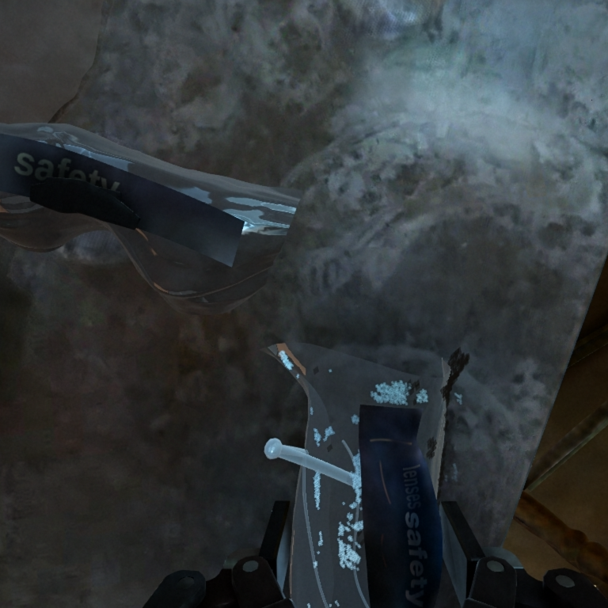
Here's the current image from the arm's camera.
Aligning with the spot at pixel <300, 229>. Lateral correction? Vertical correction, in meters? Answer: Left 0.030 m, then up 0.127 m.
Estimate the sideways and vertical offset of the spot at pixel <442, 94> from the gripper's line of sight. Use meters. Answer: Right 0.037 m, then up 0.190 m.
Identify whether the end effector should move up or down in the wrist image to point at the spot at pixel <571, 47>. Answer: Up.
